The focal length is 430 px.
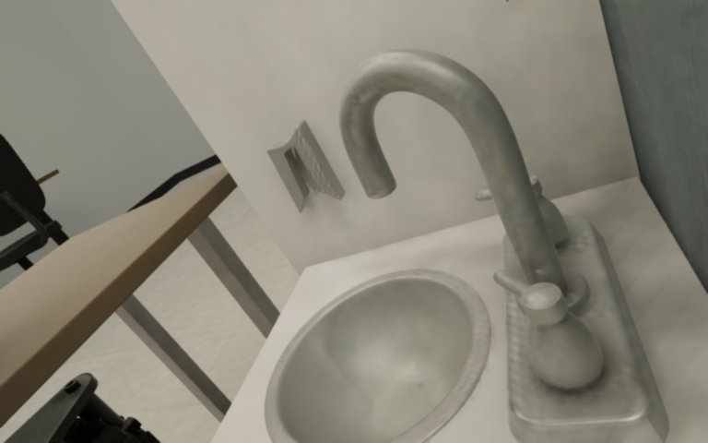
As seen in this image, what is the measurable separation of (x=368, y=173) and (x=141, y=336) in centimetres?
69.1

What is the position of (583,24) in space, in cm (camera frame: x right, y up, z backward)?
(14.0, 12.0, -26.3)

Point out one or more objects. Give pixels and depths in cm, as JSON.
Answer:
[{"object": "tap handle", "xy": [580, 366], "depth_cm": 17.4}, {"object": "spout", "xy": [395, 66], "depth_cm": 19.0}, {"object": "sink bowl", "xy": [400, 377], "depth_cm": 33.1}]

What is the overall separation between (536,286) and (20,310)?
0.490 meters

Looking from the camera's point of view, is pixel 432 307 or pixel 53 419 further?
pixel 432 307

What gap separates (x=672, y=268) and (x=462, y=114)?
0.147m

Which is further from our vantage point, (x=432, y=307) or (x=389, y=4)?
(x=432, y=307)

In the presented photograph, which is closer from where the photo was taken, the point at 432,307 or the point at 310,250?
the point at 432,307

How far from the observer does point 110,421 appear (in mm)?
122

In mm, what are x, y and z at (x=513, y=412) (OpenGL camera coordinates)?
(70, -83, -189)

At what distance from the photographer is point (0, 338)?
381mm

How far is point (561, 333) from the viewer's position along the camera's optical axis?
174 mm

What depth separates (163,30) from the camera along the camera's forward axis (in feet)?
1.100

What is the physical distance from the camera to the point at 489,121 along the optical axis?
0.593 ft

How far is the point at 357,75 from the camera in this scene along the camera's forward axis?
0.680 ft

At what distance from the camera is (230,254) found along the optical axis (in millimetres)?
621

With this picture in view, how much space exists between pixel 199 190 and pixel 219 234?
11.8 centimetres

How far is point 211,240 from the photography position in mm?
598
